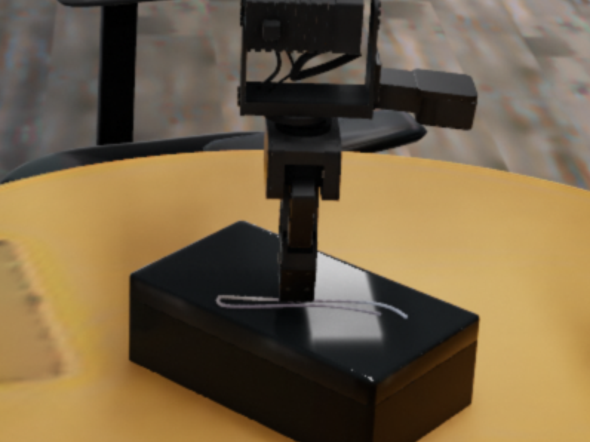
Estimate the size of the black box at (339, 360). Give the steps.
True span ≈ 28.0 cm
Opposite edges: (129, 276), (462, 410)
Span in pixels = √((462 − 129)² + (410 − 276)²) = 359 px
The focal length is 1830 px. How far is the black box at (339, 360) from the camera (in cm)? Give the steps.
Distance = focal length × true span / span in pixels = 1830 × 28.0 / 359 = 142.7 cm
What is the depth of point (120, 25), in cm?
243.1
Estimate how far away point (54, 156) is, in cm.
243.3
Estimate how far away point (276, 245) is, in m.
1.51
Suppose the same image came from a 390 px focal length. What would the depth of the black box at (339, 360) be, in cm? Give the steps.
Distance = focal length × true span / span in pixels = 390 × 28.0 / 359 = 30.4 cm
